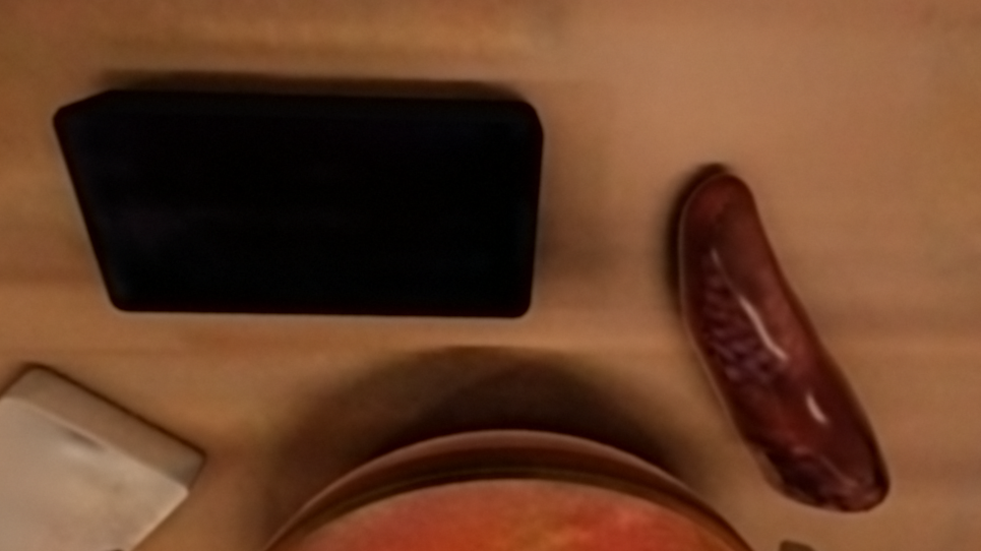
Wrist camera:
fingertips to the dark red pepper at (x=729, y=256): right: 78 mm / up: 61 mm / forward: 43 mm
point (x=391, y=364) relative to gripper: left: 32 mm / up: 11 mm / forward: 80 mm
up/down move to align with the black rectangular block (tool frame): up: 84 mm
gripper-frame offset to point (x=481, y=339): right: 2 mm / up: 22 mm / forward: 78 mm
the black rectangular block left-right offset from the gripper axis: left: 34 mm
point (x=613, y=391) lateral side relative to the gripper: right
